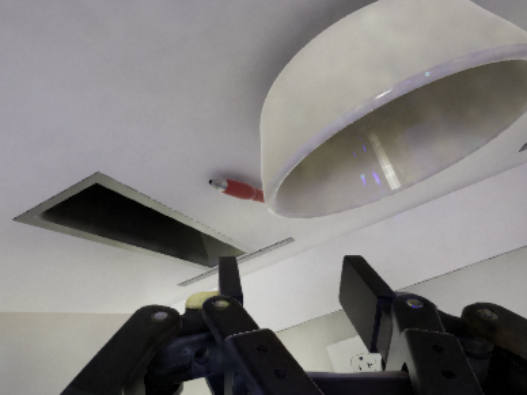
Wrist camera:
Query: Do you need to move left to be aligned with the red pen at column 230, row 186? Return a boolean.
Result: true
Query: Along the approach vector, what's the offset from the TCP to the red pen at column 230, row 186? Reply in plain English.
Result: In the gripper's forward direction, the gap from the tips to the red pen at column 230, row 186 measures 5.3 in.
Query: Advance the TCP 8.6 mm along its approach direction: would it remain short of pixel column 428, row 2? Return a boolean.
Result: true
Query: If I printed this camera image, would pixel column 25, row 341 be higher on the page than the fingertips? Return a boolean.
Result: False.
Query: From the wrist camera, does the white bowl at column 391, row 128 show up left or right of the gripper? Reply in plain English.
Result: In the photo, the white bowl at column 391, row 128 is found to the right of the gripper.
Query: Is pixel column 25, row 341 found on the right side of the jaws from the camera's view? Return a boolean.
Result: false
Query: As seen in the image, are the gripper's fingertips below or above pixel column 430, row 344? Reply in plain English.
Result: The gripper's fingertips appear above pixel column 430, row 344 in the image.
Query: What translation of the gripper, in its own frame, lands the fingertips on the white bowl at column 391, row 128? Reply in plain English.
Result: The TCP reaches the white bowl at column 391, row 128 after a tool-frame translation of 3.1 in to the right, 2.0 in up and 3.9 in forward.
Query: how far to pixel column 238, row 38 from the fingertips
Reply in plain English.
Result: From the end effector fingertips to pixel column 238, row 38 it is 4.1 in.
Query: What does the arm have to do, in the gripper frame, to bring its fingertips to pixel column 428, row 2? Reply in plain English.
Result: In the end effector's own frame, reaching pixel column 428, row 2 takes a move of 2.0 in to the right, 4.1 in up and 0.8 in forward.
